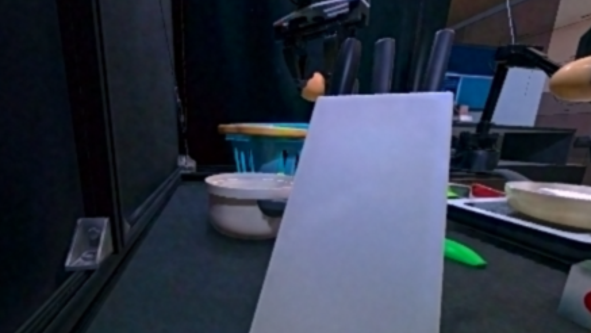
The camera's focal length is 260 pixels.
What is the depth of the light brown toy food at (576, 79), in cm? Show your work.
Physical size: about 3.9 cm
Endpoints: (573, 61), (580, 101)
Apparent size = sqrt((580 - 573)^2 + (101 - 61)^2) = 41 px
Distance from the camera = focal length * physical size / apparent size = 260 * 3.9 / 41 = 24.7 cm
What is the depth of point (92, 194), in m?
0.187
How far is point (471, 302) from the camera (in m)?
0.185
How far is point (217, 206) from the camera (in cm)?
27.7
